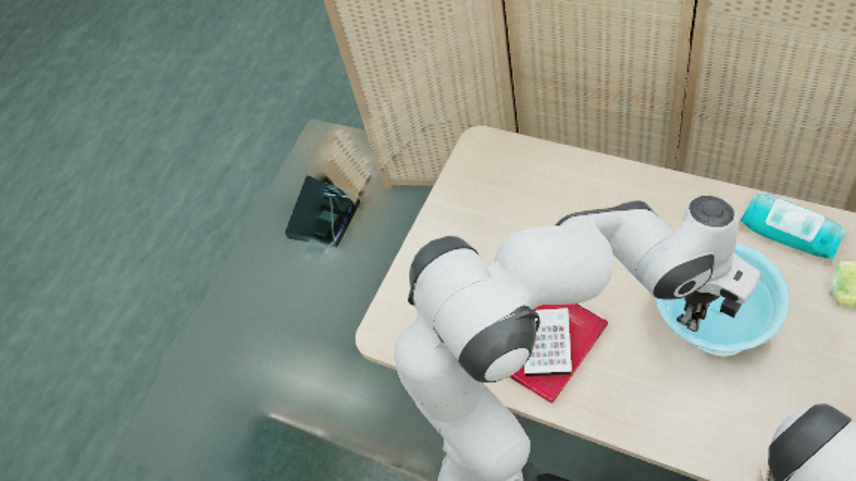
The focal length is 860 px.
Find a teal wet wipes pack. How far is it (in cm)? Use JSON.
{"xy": [785, 217], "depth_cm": 186.3}
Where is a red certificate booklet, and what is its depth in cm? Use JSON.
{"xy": [581, 342], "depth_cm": 182.6}
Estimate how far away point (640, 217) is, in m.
1.40
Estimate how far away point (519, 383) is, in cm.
180.7
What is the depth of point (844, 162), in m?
2.25
